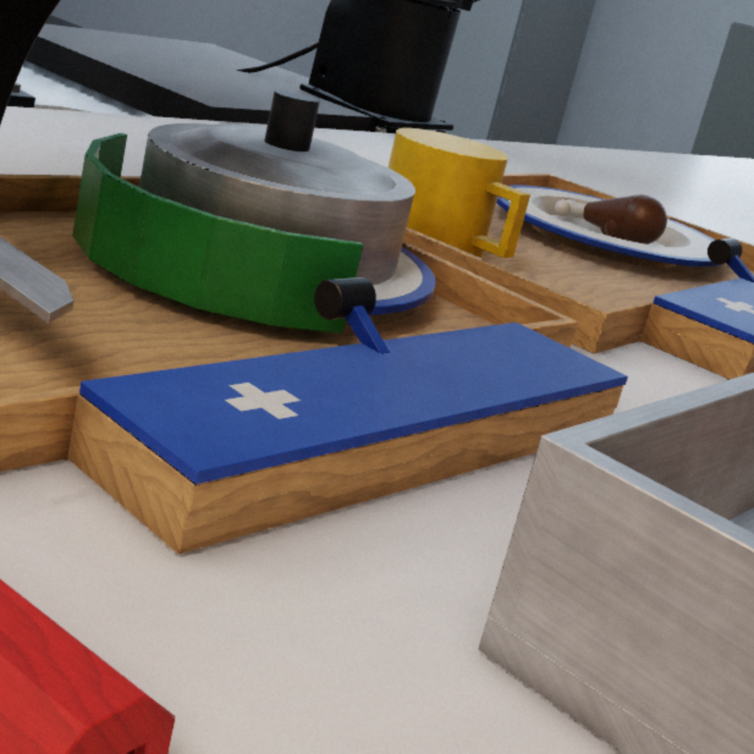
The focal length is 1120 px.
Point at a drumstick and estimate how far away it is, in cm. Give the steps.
Pixel: (618, 219)
Edge pixels: (557, 202), (667, 223)
Size in pixels = √((667 − 557)² + (223 − 202)²) = 112 px
Actual size ≈ 6.0 cm
Depth = focal length × actual size / size in pixels = 1120 × 6.0 / 112 = 60.0 cm
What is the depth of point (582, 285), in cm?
49.2
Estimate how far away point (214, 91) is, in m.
0.749
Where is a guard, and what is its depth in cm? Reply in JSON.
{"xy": [246, 268], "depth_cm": 33.3}
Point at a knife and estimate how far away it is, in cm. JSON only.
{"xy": [1, 264], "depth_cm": 27.9}
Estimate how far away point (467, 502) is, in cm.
27.4
